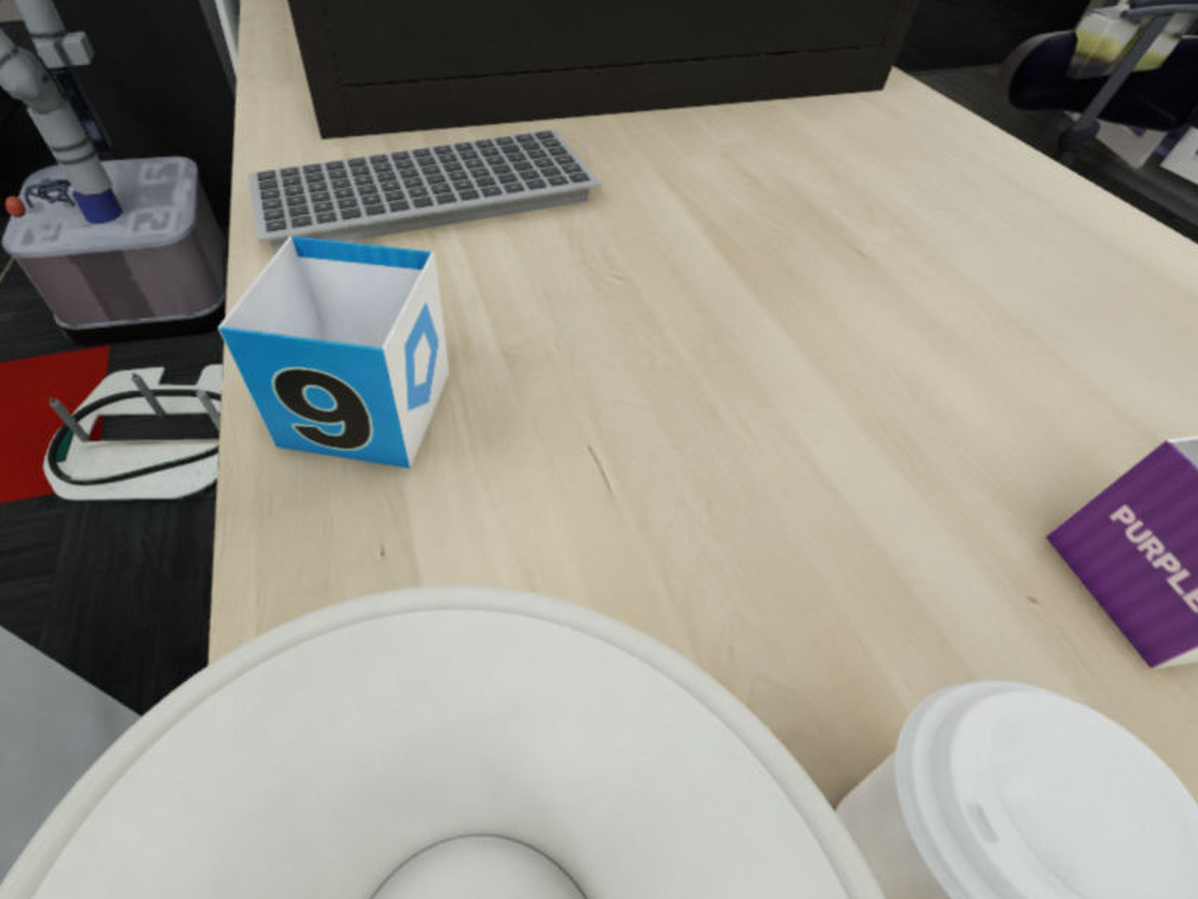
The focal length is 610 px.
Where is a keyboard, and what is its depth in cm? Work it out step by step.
Position in the image: (532, 169)
Opposite edges: (253, 214), (584, 163)
Size in pixels = sqrt((584 - 253)^2 + (214 - 163)^2) = 335 px
True size ≈ 30.0 cm
Depth = focal length * true size / size in pixels = 610 * 30.0 / 335 = 54.6 cm
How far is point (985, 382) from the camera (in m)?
0.423
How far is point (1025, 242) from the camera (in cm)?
52.8
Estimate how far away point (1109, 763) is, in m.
0.178
